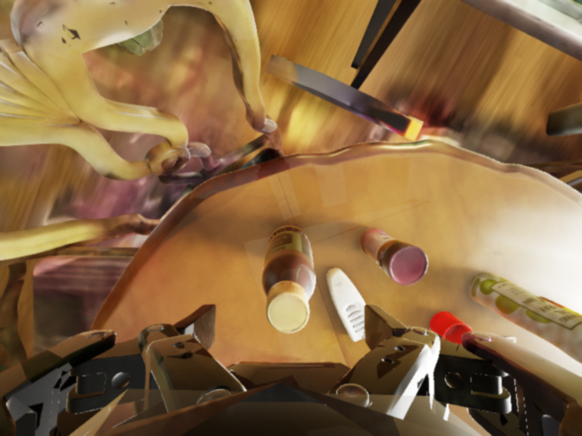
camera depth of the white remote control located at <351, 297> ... 0.361 m
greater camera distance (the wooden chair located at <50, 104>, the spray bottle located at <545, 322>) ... the spray bottle
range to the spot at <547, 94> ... 1.066 m
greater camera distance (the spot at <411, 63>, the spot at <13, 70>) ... the spot at <411, 63>
